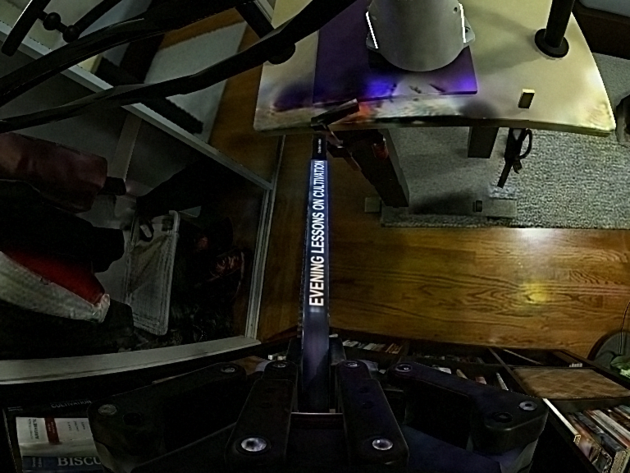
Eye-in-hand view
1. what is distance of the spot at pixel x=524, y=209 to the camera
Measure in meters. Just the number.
1.195
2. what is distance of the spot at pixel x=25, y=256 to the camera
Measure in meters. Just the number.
0.613
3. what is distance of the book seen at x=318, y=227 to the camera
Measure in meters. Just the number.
0.189
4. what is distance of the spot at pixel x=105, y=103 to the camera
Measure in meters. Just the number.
0.077
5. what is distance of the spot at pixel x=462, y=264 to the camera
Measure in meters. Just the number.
1.277
